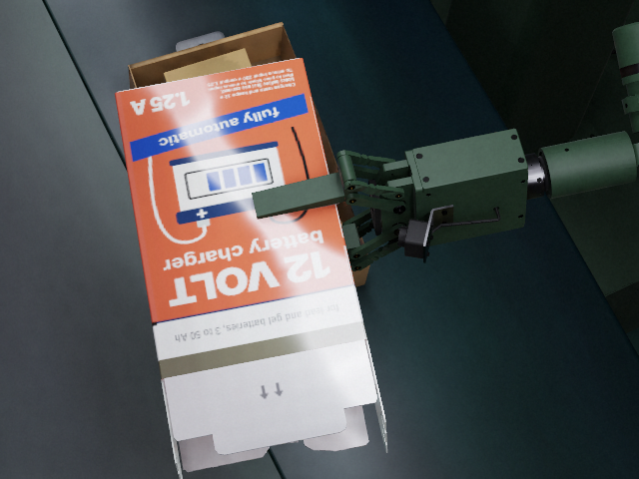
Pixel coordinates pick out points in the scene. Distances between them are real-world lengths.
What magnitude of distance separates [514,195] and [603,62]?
0.652m

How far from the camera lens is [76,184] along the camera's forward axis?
185.4 cm

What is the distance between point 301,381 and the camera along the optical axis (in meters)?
1.461

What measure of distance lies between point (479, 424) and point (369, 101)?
0.344m

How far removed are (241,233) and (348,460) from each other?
328mm

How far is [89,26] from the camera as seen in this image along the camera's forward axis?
1.912 m

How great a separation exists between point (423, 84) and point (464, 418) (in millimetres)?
345

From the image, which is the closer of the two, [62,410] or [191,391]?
[191,391]

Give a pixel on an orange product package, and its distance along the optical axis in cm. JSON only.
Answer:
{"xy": [284, 333], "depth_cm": 148.4}

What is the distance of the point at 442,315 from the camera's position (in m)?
1.824

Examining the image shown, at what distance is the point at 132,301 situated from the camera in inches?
71.43

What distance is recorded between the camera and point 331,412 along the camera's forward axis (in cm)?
144.5

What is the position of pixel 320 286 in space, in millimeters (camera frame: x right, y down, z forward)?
(1, 37, 1504)

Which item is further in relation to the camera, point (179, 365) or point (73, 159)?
point (73, 159)

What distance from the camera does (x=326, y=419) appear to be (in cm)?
144.2

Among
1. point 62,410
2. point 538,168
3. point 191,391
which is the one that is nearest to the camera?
point 191,391

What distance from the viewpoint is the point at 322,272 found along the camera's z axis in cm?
151.0

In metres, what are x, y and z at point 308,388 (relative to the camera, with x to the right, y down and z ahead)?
(-0.009, 0.113, 1.457)
